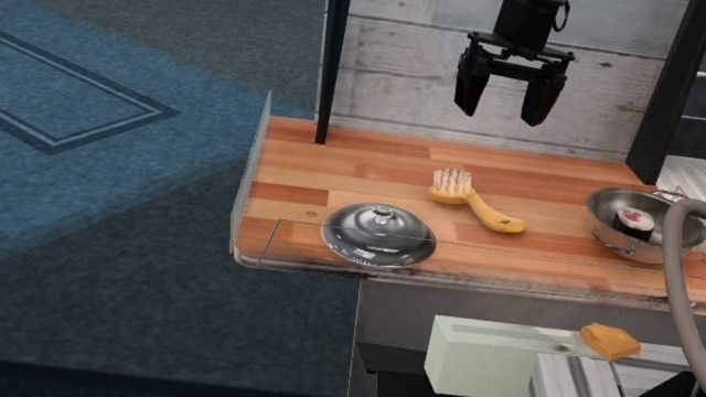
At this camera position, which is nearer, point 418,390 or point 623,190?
point 418,390

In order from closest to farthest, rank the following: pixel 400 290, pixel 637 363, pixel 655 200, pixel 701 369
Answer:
pixel 701 369, pixel 637 363, pixel 400 290, pixel 655 200

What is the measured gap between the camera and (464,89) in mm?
606

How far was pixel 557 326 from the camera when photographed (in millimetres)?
562

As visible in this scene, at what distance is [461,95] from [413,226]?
13.3 centimetres

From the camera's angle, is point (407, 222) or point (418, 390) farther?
point (407, 222)

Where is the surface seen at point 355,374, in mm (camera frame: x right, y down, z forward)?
(2, 142, 589)

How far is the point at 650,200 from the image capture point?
0.630 m

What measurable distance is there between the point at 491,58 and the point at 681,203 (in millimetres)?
283

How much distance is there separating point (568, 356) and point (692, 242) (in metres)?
0.248

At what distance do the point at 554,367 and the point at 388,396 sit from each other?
93 millimetres

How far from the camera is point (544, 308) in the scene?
1.818ft

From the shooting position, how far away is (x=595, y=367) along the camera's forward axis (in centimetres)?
39.7

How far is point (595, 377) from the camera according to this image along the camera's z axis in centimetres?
39.0

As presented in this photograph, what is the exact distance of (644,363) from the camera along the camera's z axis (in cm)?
40.4

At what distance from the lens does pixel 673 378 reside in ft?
1.266

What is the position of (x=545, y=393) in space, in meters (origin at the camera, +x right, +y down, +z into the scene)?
(0.100, 0.101, 0.377)
